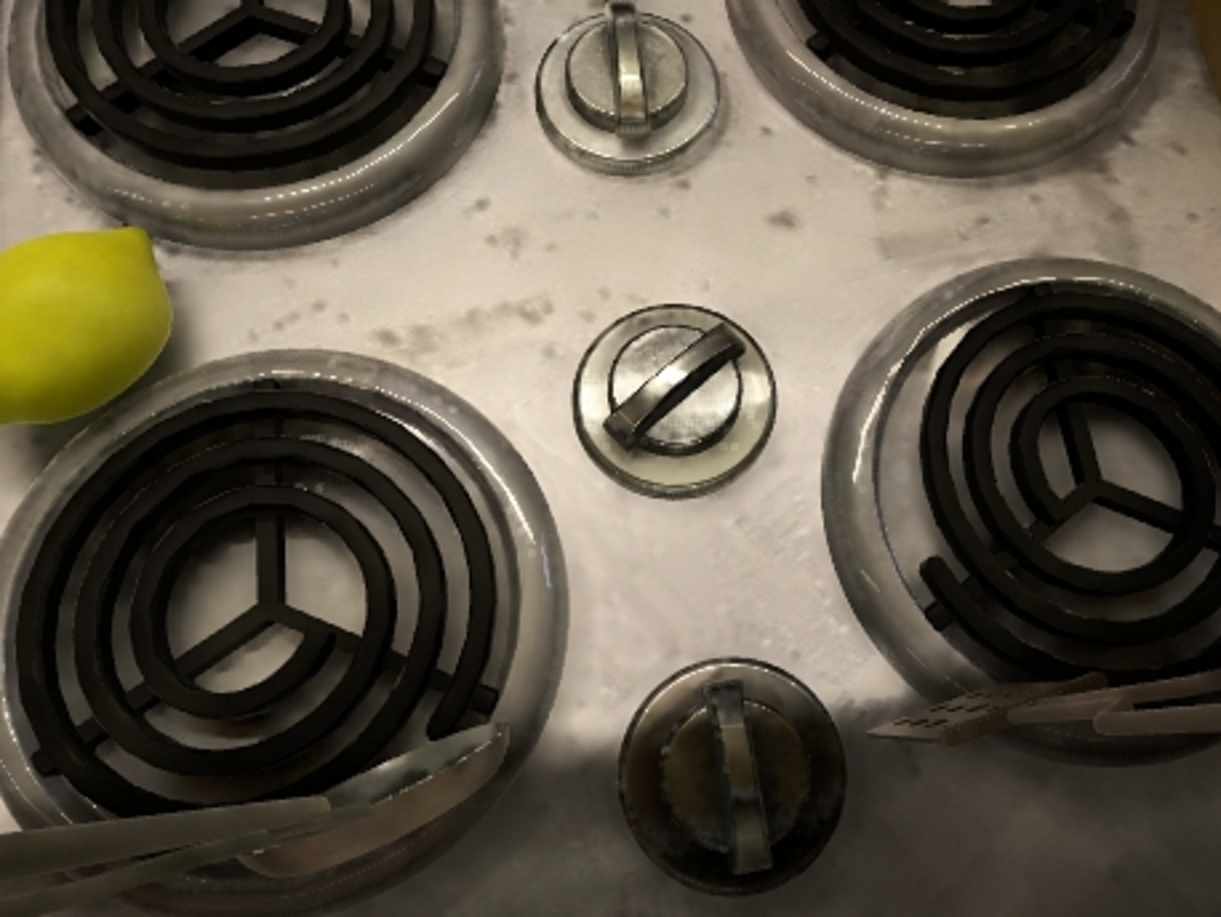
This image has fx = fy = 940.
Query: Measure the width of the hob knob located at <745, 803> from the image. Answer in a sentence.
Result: I'd estimate 3.4 cm.
